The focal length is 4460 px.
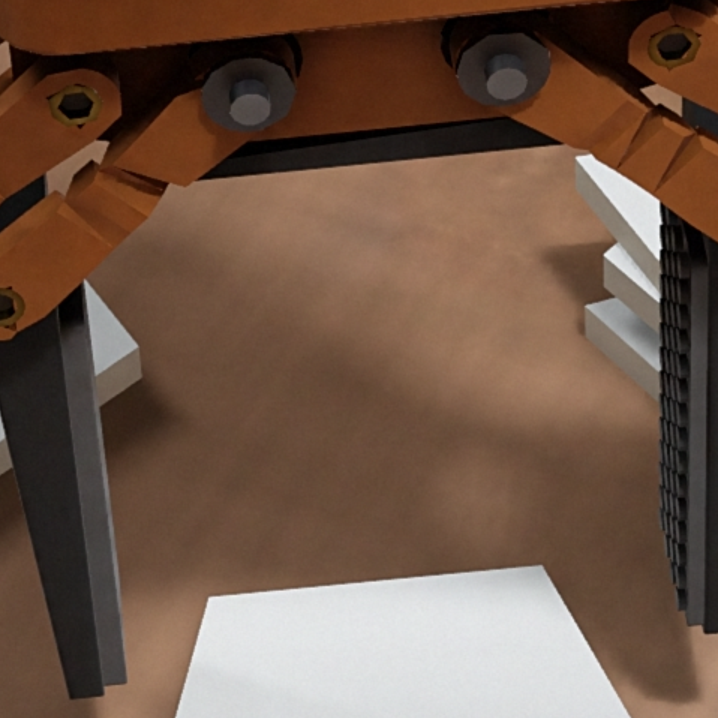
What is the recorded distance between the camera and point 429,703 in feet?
1.891

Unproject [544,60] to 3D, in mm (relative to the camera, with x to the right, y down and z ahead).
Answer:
(20, -33, 492)

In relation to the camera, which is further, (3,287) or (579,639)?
(579,639)

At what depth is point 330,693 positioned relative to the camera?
0.578 m

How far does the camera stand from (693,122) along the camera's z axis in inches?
20.65

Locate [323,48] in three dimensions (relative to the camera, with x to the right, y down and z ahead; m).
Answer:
(-0.004, -0.034, 0.495)

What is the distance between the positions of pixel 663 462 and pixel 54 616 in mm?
80

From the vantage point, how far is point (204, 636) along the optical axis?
0.587 metres

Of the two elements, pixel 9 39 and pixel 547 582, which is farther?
pixel 547 582

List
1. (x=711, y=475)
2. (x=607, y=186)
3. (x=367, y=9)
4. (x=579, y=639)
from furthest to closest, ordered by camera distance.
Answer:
(x=607, y=186), (x=579, y=639), (x=711, y=475), (x=367, y=9)

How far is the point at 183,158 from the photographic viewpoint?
19.60 inches

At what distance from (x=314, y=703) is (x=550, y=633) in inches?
1.30

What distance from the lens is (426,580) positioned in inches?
23.33

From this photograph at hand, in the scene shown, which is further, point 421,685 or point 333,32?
point 421,685

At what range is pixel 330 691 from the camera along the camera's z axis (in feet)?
1.898

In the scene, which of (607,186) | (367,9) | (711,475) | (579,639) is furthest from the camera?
(607,186)

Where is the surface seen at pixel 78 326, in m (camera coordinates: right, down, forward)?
(-0.033, -0.004, 0.521)

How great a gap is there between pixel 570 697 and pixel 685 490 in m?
0.039

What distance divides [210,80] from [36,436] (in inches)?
2.44

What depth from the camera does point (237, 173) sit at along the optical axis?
1.661 ft

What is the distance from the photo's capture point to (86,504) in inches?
21.28

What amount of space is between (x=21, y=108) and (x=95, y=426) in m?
0.055

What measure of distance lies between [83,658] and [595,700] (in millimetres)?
68
